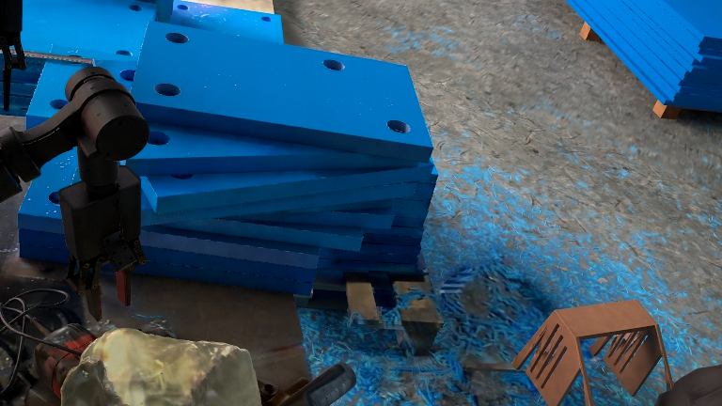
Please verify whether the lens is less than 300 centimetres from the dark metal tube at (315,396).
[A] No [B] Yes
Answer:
B
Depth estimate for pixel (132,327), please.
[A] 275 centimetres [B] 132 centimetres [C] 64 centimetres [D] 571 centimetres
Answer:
B
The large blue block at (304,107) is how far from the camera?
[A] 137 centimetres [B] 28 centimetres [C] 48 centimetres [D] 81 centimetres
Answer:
A
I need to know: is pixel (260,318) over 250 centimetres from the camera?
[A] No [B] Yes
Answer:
A
